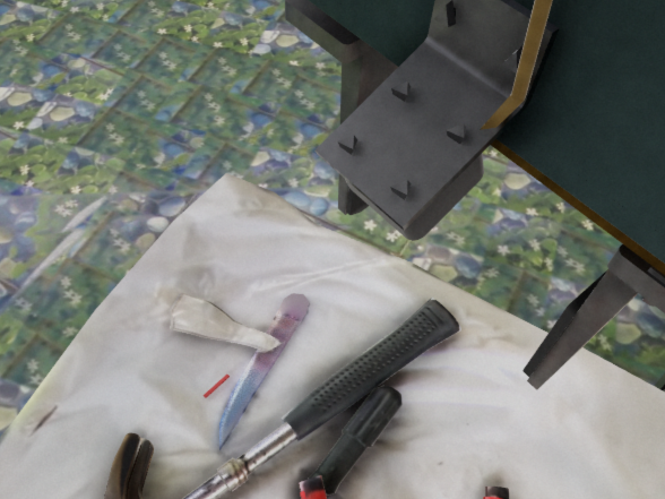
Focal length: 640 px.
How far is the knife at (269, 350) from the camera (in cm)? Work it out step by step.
Actual size ≈ 11.6 cm
Edges: (219, 440), (301, 294)
Size in pixels = √((301 - 219)² + (440 - 294)²) = 167 px
Depth = focal length × actual size / size in pixels = 640 × 11.6 / 167 = 44.5 cm
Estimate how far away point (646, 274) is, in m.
0.134
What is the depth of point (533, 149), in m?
0.136
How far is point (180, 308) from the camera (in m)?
0.453
